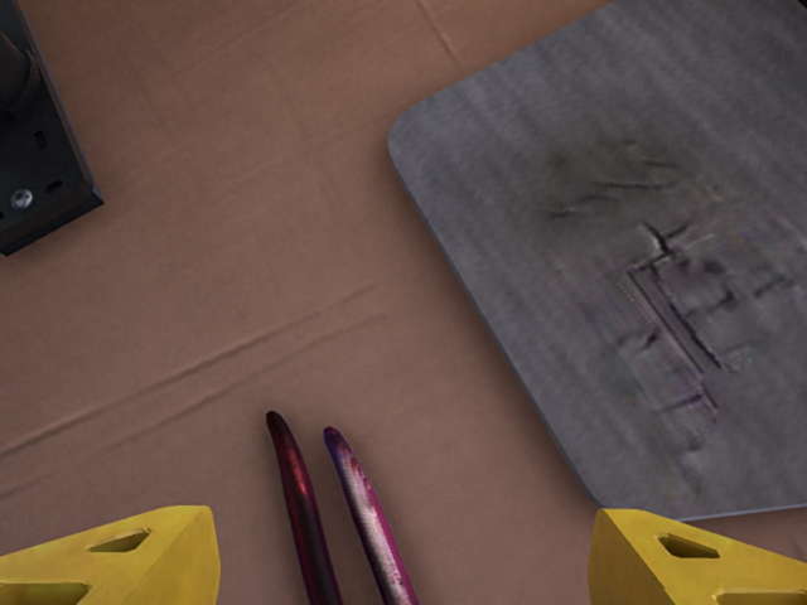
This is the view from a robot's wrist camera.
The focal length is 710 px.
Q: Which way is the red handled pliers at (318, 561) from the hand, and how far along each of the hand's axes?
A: Left 3.7 centimetres, down 16.3 centimetres, forward 14.2 centimetres
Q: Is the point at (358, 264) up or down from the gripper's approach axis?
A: Down
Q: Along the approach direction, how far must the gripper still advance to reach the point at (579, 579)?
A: 13.8 centimetres
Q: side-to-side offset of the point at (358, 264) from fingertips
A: Left 2.5 centimetres
